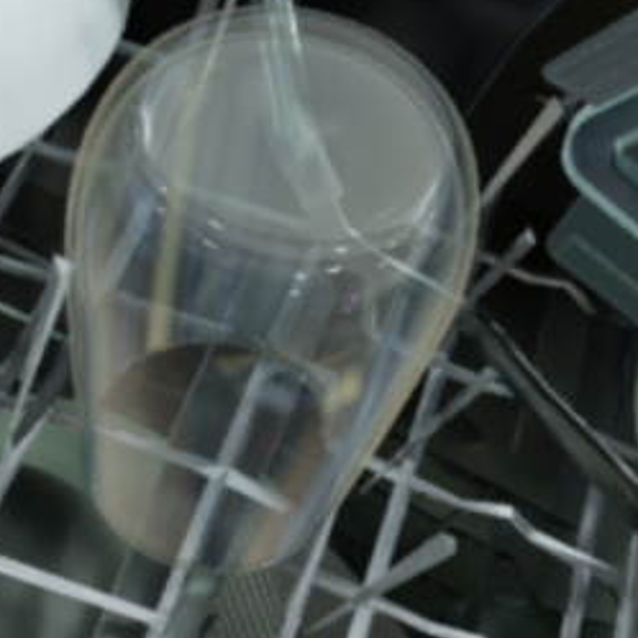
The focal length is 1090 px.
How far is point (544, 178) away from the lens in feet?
3.42

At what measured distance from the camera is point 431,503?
860mm

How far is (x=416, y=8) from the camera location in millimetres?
334

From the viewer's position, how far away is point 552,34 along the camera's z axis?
928 millimetres

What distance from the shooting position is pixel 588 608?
68.0 cm

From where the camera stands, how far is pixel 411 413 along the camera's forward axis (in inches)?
32.81

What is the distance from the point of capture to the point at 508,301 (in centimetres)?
100.3

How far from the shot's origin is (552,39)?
931mm

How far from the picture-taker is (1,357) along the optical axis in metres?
0.78
